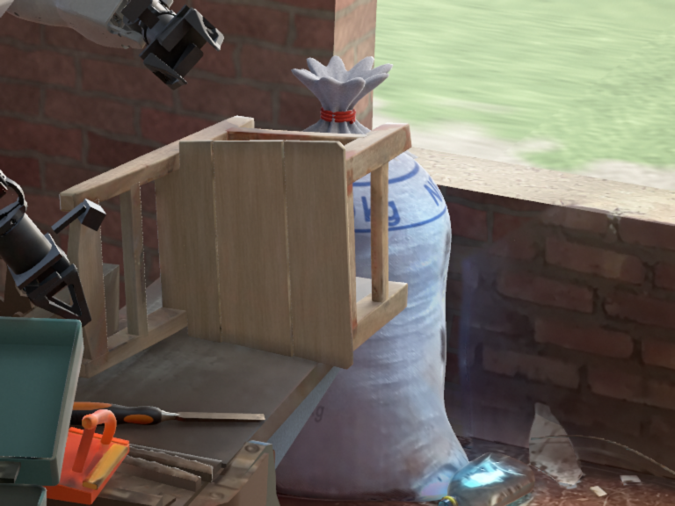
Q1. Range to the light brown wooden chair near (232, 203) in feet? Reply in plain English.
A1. Around 9.4 ft.

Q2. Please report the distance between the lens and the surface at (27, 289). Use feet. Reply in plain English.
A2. Maybe 8.3 ft.

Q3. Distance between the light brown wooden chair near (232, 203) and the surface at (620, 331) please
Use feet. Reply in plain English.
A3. roughly 5.6 ft

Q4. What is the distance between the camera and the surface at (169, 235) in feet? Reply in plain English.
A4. 9.5 ft or so.

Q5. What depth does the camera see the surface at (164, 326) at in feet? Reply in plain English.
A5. The depth is 9.4 ft.

